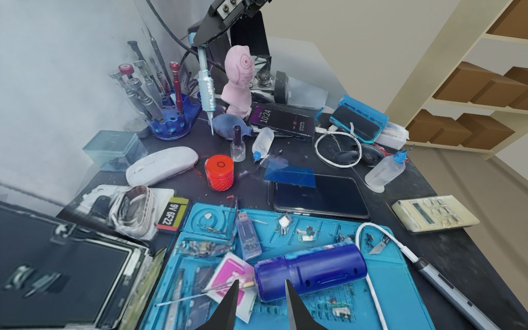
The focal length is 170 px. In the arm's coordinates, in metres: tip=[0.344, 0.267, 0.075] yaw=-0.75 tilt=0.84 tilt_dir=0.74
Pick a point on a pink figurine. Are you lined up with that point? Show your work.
Pink figurine: at (239, 59)
Spot straight below the gripper: (252, 300)
Offset right in the picture ≈ -0.050 m
Offset up in the picture ≈ 0.370 m
Picture right, in the arm's axes = (cos(yaw), sin(yaw)) = (cos(-0.75), sin(-0.75)) = (0.732, -0.682)
Picture up, in the arm's axes = (-sin(yaw), cos(yaw)) = (0.682, 0.732)
Move = offset right × picture right + offset up × picture up = -0.050 × (0.732, -0.682) + 0.370 × (0.682, 0.732) = (0.216, 0.305) m
New position = tip + move = (0.344, 0.267) + (0.216, 0.305) = (0.560, 0.572) m
Distance to move = √(0.216² + 0.305²) = 0.374 m
Lined up (within 0.02 m)? 0.374 ≥ 0.02, so no
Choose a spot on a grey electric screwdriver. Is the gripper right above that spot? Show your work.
Grey electric screwdriver: at (466, 310)
Spot straight below the gripper: (252, 300)
Offset right in the picture ≈ 0.235 m
Offset up in the picture ≈ -0.006 m
Picture right, in the arm's axes = (cos(yaw), sin(yaw)) = (cos(-0.75), sin(-0.75)) = (0.732, -0.682)
Picture up, in the arm's axes = (-sin(yaw), cos(yaw)) = (0.682, 0.732)
Move = offset right × picture right + offset up × picture up = 0.235 × (0.732, -0.682) + (-0.006) × (0.682, 0.732) = (0.168, -0.165) m
New position = tip + move = (0.344, 0.267) + (0.168, -0.165) = (0.512, 0.102) m
Distance to move = √(0.168² + (-0.165)²) = 0.235 m
Lined up (within 0.02 m)? 0.235 ≥ 0.02, so no
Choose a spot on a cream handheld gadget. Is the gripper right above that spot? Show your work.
Cream handheld gadget: at (446, 214)
Spot straight below the gripper: (252, 300)
Offset right in the picture ≈ 0.292 m
Offset up in the picture ≈ 0.106 m
Picture right, in the arm's axes = (cos(yaw), sin(yaw)) = (cos(-0.75), sin(-0.75)) = (0.732, -0.682)
Picture up, in the arm's axes = (-sin(yaw), cos(yaw)) = (0.682, 0.732)
Move = offset right × picture right + offset up × picture up = 0.292 × (0.732, -0.682) + 0.106 × (0.682, 0.732) = (0.286, -0.122) m
New position = tip + move = (0.344, 0.267) + (0.286, -0.122) = (0.630, 0.145) m
Distance to move = √(0.286² + (-0.122)²) = 0.311 m
Lined up (within 0.02 m)? 0.311 ≥ 0.02, so no
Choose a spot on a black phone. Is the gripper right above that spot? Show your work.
Black phone: at (322, 200)
Spot straight below the gripper: (252, 300)
Offset right in the picture ≈ 0.105 m
Offset up in the picture ≈ 0.125 m
Picture right, in the arm's axes = (cos(yaw), sin(yaw)) = (cos(-0.75), sin(-0.75)) = (0.732, -0.682)
Picture up, in the arm's axes = (-sin(yaw), cos(yaw)) = (0.682, 0.732)
Move = offset right × picture right + offset up × picture up = 0.105 × (0.732, -0.682) + 0.125 × (0.682, 0.732) = (0.162, 0.020) m
New position = tip + move = (0.344, 0.267) + (0.162, 0.020) = (0.506, 0.287) m
Distance to move = √(0.162² + 0.020²) = 0.163 m
Lined up (within 0.02 m)? 0.163 ≥ 0.02, so no
